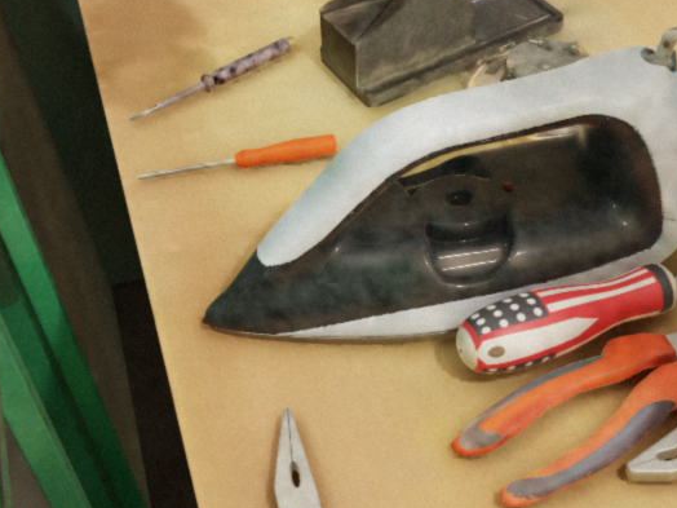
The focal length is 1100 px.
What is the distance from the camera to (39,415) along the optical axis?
0.62 metres

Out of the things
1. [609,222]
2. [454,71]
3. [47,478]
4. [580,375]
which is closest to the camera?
[580,375]

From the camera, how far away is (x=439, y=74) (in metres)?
0.74

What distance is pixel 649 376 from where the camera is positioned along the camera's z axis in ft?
1.76

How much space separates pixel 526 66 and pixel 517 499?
308 mm

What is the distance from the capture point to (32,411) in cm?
62.1

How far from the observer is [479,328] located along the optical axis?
53.6cm

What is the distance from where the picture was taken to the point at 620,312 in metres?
0.56

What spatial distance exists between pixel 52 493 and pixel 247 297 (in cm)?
19.8

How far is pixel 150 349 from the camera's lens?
1.65 meters

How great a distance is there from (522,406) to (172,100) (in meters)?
0.34

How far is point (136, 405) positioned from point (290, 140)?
0.96 meters

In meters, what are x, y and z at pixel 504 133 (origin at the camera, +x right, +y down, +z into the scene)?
(0.081, -0.058, 0.538)

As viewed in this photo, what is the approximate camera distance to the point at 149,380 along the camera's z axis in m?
1.60

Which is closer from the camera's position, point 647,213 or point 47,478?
point 647,213

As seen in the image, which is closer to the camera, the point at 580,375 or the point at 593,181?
the point at 580,375

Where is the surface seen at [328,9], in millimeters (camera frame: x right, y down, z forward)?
(-6, -162, 737)

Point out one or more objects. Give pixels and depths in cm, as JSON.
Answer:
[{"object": "orange combination pliers", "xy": [647, 465], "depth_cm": 50.1}]
